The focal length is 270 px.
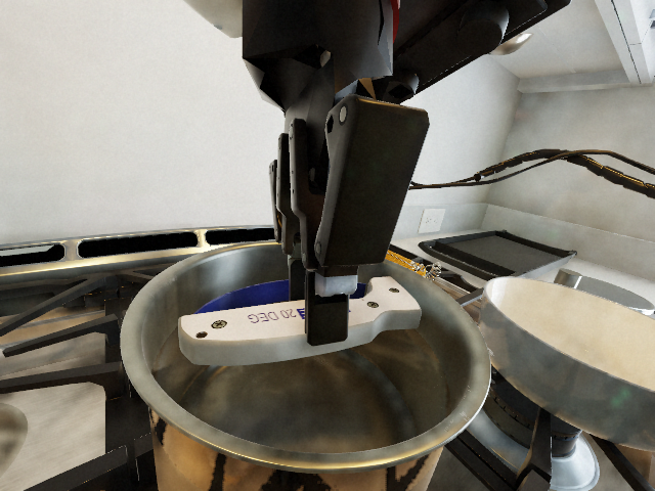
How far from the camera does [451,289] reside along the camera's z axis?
1.646ft

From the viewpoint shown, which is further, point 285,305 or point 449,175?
point 449,175

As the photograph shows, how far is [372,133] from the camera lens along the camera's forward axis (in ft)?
0.260

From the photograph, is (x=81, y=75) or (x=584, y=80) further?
(x=584, y=80)

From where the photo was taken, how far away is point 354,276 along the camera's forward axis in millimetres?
120

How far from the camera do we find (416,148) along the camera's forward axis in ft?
0.286

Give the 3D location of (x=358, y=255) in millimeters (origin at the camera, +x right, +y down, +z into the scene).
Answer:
(12, 4, 103)

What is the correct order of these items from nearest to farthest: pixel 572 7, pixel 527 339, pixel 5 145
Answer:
pixel 527 339
pixel 5 145
pixel 572 7

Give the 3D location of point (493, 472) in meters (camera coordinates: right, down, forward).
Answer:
(0.127, 0.173, 0.207)

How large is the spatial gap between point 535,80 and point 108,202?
1228 millimetres

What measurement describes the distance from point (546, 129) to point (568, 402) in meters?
1.071

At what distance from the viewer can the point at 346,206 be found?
89 millimetres

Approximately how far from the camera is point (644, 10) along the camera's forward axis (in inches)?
18.75

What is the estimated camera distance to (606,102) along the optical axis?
817 millimetres

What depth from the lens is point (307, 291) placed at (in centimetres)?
12.8

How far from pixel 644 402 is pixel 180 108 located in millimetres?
563

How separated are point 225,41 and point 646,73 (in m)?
0.982
